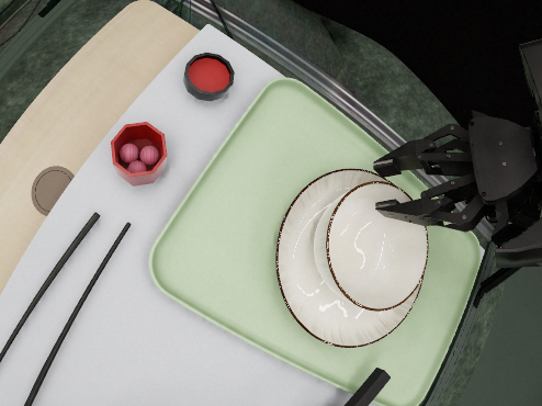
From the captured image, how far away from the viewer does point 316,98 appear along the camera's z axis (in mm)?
368

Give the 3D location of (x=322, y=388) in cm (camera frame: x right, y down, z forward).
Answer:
(5.7, 20.3, 33.1)

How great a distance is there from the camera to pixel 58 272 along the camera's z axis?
0.260 m

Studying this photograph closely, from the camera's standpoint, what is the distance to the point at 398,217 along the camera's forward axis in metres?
0.292

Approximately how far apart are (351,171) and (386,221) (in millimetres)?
64

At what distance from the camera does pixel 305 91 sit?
14.42 inches

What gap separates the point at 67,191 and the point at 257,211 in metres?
0.185

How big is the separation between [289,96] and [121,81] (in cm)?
18.6

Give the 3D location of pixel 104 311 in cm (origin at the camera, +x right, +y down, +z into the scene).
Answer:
(-15.2, 9.8, 27.3)

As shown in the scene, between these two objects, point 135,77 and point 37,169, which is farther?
point 135,77

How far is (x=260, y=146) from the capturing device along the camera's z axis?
0.344 meters

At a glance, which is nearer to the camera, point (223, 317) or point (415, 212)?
point (415, 212)

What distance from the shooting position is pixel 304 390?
0.324m

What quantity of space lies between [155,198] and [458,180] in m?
0.267

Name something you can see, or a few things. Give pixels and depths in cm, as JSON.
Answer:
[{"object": "sauce dish", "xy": [202, 75], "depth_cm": 32.4}, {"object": "white bowl", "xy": [371, 258], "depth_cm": 34.3}]

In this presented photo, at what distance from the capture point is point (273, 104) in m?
0.357

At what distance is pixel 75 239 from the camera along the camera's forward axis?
268 millimetres

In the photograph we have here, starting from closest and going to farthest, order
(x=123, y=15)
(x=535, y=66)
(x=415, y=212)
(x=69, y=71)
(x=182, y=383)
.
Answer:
(x=535, y=66) → (x=415, y=212) → (x=182, y=383) → (x=69, y=71) → (x=123, y=15)
